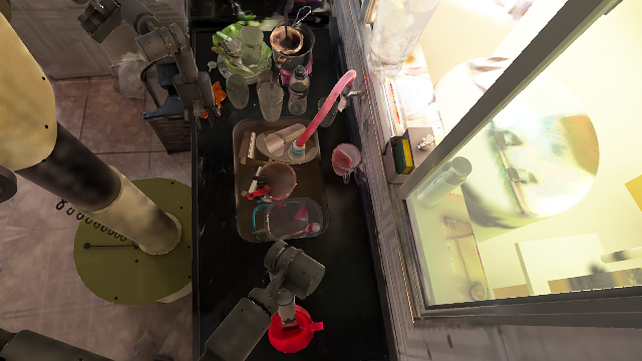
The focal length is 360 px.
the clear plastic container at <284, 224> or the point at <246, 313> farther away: clear plastic container at <284, 224>
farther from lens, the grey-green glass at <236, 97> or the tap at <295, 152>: grey-green glass
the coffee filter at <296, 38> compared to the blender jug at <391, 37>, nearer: blender jug
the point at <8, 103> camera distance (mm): 568
